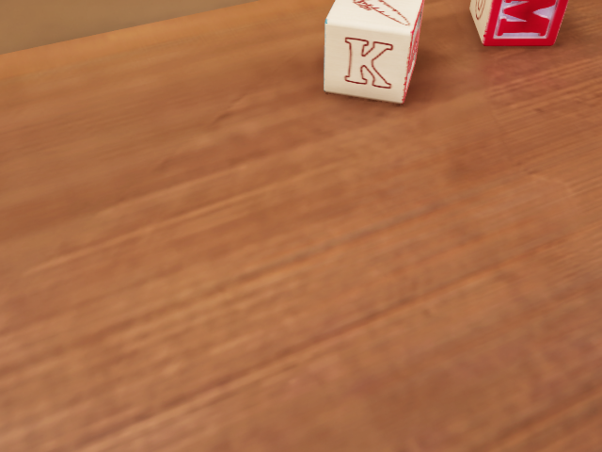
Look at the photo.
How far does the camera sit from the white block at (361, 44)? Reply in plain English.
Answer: Somewhere near 20.9 centimeters.
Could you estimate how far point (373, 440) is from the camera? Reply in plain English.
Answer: It's 13.7 centimeters away.
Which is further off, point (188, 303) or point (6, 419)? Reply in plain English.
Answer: Point (188, 303) is the more distant one.
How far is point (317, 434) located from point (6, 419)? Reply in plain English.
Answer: It comes to 7.2 centimeters.
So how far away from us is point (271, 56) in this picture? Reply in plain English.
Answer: About 24.6 centimeters from the camera.
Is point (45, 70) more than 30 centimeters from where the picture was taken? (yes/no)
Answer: No.
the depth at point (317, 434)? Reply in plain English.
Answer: About 13.8 centimeters.
